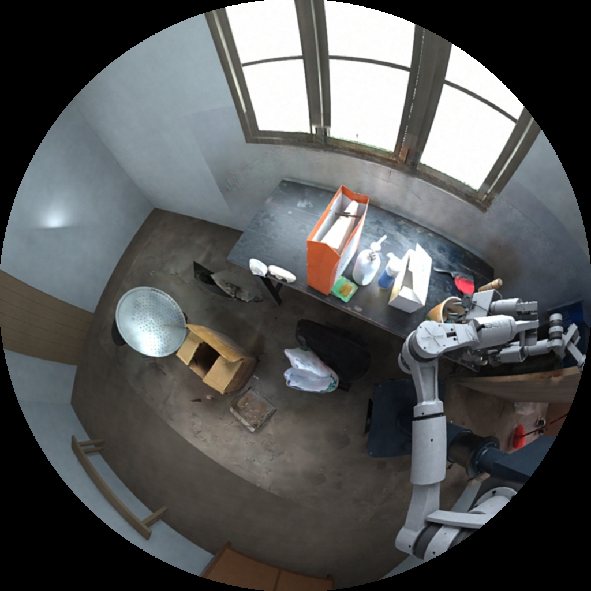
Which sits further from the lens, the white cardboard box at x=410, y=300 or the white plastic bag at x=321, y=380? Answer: The white plastic bag, by depth.
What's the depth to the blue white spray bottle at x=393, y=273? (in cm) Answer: It's about 61.6 cm away.
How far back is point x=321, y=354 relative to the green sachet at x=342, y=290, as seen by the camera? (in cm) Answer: Something like 33.4 cm.
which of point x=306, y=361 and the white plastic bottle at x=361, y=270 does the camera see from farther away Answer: I think point x=306, y=361.
